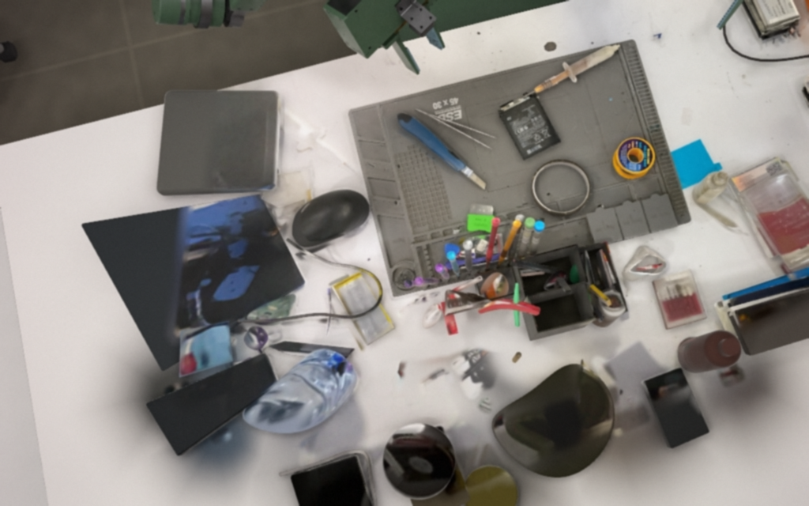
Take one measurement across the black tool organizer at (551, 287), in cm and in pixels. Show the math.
Real span ≈ 28.1 cm
Edges: (423, 316), (618, 280)
Span in pixels = √((618 − 423)² + (316 − 280)²) = 198 px
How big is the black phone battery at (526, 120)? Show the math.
Real span ≈ 8.9 cm
Edges: (516, 100), (541, 151)
Span in pixels = √((541 − 516)² + (151 − 100)²) = 57 px
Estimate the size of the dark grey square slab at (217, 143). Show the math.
Real span ≈ 18.0 cm
Edges: (160, 143), (278, 143)
Span in pixels = 278 − 160 = 118 px
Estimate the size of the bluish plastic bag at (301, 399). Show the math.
Real span ≈ 15.1 cm
Edges: (267, 430), (347, 359)
Span in pixels = √((347 − 267)² + (430 − 359)²) = 107 px
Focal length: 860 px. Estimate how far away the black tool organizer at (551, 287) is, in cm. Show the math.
Depth = focal length × real span ÷ span in pixels = 860 × 28.1 ÷ 198 = 122.1 cm
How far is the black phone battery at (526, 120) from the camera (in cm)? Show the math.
Depth = focal length × real span ÷ span in pixels = 860 × 8.9 ÷ 57 = 134.3 cm
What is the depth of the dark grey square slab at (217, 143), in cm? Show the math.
Depth = focal length × real span ÷ span in pixels = 860 × 18.0 ÷ 118 = 131.2 cm
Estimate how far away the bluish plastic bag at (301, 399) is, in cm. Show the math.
Depth = focal length × real span ÷ span in pixels = 860 × 15.1 ÷ 107 = 121.4 cm
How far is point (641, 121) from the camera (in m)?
1.286
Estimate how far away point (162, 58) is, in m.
2.134
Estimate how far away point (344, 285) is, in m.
1.258
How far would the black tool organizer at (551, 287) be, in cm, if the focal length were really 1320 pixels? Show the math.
Depth = focal length × real span ÷ span in pixels = 1320 × 28.1 ÷ 198 = 187.3 cm
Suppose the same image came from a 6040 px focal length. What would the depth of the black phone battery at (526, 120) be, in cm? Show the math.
Depth = focal length × real span ÷ span in pixels = 6040 × 8.9 ÷ 57 = 943.1 cm
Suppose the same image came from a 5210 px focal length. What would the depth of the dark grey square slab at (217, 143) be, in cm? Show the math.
Depth = focal length × real span ÷ span in pixels = 5210 × 18.0 ÷ 118 = 794.7 cm
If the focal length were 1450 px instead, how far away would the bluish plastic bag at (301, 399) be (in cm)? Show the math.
Depth = focal length × real span ÷ span in pixels = 1450 × 15.1 ÷ 107 = 204.6 cm
